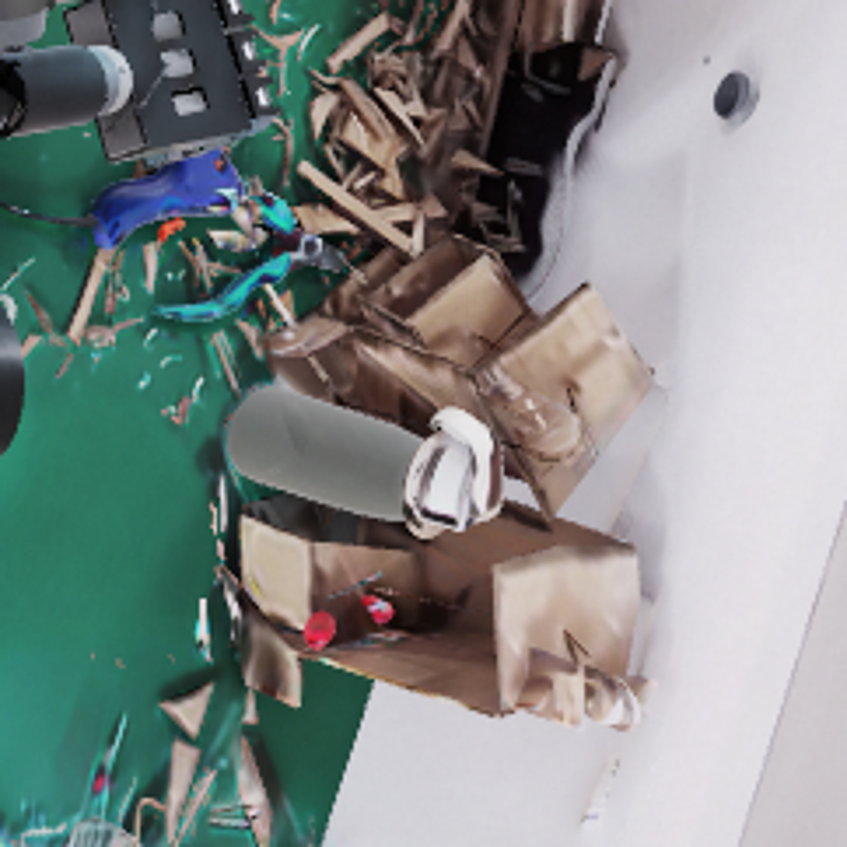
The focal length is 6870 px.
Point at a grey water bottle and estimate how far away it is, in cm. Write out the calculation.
Pixel: (281, 453)
Edges: (308, 500), (339, 406)
Span in pixels = √((339 − 308)² + (500 − 406)²) = 99 px
Actual span ≈ 6.6 cm
Distance from the camera = focal length × actual span ÷ span in pixels = 6870 × 6.6 ÷ 99 = 458.0 cm
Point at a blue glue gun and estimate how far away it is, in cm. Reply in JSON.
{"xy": [134, 197], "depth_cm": 455.1}
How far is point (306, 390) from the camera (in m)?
4.676
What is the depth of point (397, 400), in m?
4.649
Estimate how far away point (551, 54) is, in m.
4.751
